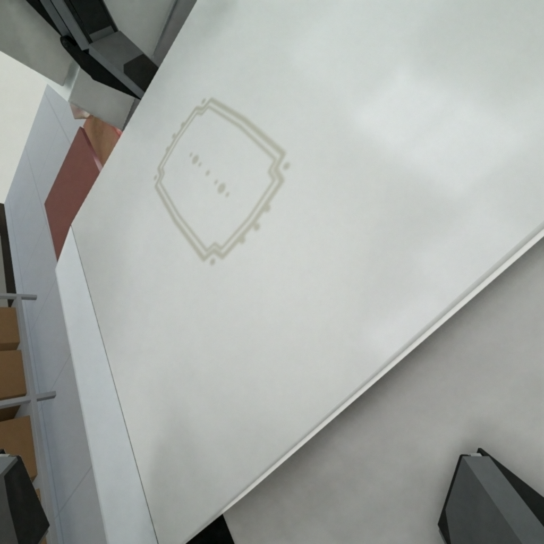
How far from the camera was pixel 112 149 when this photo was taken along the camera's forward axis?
3.391 feet

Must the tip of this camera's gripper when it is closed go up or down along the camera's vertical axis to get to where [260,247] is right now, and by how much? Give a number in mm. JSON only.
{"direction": "up", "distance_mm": 55}

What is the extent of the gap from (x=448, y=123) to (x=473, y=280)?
38 millimetres

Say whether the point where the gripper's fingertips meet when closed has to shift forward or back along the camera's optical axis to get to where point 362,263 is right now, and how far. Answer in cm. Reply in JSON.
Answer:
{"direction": "back", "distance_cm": 1.8}

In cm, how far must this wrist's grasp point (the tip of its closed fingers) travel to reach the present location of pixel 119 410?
6.6

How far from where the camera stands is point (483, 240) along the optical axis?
2.25 inches

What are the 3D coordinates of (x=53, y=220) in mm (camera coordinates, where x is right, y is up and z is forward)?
(-1031, 245, 1286)

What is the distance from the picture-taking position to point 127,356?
121 millimetres

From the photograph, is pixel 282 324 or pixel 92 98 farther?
pixel 92 98

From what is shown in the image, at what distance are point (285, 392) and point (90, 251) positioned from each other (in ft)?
0.492

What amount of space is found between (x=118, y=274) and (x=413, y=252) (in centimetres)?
13.5

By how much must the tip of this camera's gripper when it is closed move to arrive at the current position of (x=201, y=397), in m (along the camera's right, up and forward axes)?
(-0.017, 0.004, 0.004)

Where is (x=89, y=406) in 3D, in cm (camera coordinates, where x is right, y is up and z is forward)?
(-9.3, -6.9, 13.9)

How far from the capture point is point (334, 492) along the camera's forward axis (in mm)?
110

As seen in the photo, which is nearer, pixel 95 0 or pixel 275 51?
pixel 275 51

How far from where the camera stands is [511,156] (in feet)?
0.188

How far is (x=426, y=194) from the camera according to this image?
2.56 inches

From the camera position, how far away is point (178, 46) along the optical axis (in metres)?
0.150

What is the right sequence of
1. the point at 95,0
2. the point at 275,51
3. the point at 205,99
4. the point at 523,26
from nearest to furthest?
1. the point at 523,26
2. the point at 275,51
3. the point at 205,99
4. the point at 95,0

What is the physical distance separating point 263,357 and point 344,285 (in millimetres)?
32

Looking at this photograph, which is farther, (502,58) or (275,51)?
(275,51)

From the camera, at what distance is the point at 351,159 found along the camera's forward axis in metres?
0.078

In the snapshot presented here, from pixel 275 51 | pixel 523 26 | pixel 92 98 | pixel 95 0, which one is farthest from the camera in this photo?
pixel 92 98

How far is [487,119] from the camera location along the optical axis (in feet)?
0.200

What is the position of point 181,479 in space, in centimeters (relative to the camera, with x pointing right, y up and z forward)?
(-3.0, -6.9, 9.0)

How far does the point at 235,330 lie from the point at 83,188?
4.398 ft
